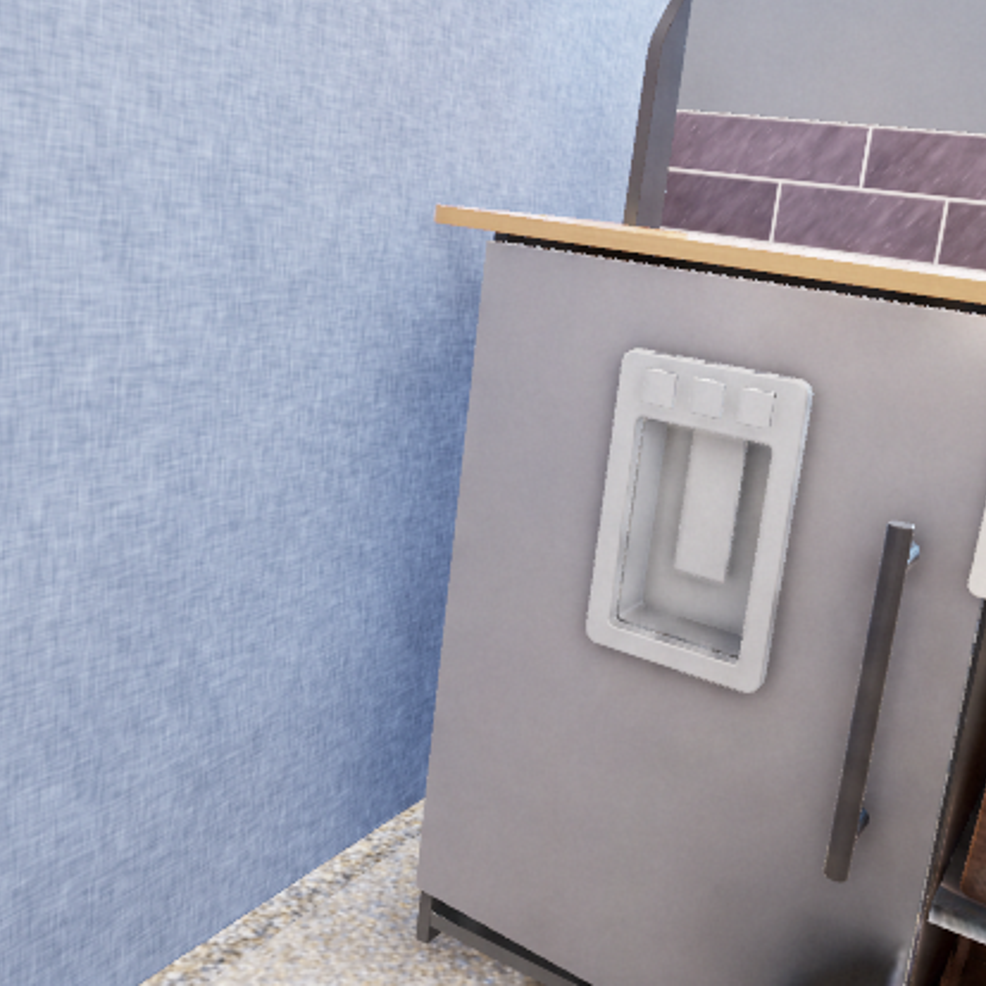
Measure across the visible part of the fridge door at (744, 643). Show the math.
Real span ≈ 33.6 cm
Endpoints: (448, 598), (966, 677)
Span in pixels = sqrt((966 - 448)^2 + (677 - 598)^2) = 524 px
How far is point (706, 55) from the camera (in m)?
0.887
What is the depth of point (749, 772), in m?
0.671
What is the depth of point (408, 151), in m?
0.765
